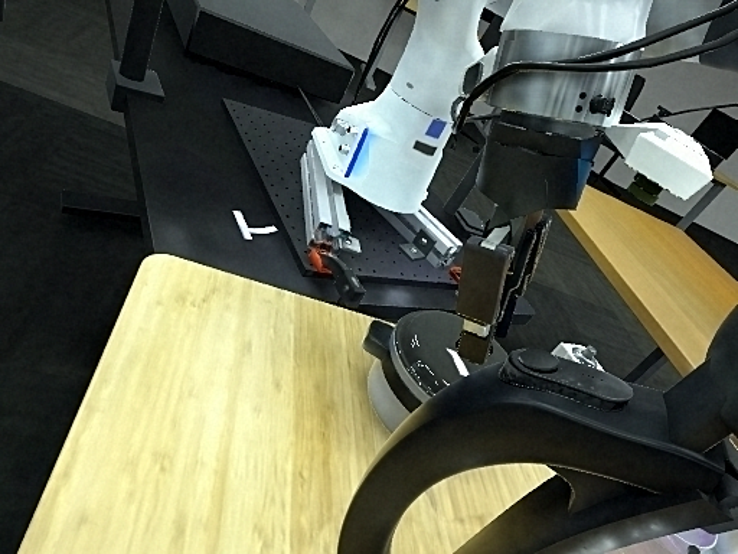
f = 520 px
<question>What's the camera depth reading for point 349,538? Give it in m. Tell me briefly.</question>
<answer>Close to 0.232 m.</answer>
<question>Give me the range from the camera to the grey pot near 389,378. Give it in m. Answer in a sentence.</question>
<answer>It's roughly 0.411 m from the lens.</answer>
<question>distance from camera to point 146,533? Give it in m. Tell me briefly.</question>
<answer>Estimated at 0.288 m.</answer>
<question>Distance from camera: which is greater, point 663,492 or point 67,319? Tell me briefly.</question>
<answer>Farther: point 67,319</answer>
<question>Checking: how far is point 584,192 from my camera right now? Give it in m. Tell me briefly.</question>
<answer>Roughly 1.856 m.</answer>
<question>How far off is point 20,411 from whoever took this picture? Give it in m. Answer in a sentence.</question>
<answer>Its depth is about 1.102 m.</answer>
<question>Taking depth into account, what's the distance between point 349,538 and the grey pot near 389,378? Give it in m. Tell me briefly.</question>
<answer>Straight line: 0.184 m.</answer>
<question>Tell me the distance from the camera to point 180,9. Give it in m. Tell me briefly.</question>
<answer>Close to 1.081 m.</answer>
